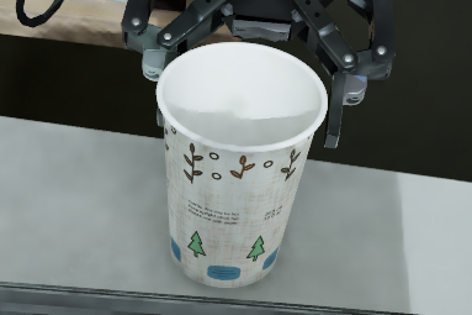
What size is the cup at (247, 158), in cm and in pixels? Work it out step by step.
Actual span ≈ 13.1 cm
Opposite edges: (237, 42), (258, 280)
Span in pixels = √((258 - 237)² + (280 - 42)²) = 239 px
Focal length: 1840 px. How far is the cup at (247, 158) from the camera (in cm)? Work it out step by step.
Distance = focal length × actual span / span in pixels = 1840 × 13.1 / 239 = 100.9 cm
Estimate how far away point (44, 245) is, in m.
1.018
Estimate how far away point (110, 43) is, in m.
1.386
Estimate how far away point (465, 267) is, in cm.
102.8
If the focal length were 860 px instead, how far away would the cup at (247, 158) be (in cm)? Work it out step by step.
Distance = focal length × actual span / span in pixels = 860 × 13.1 / 239 = 47.1 cm
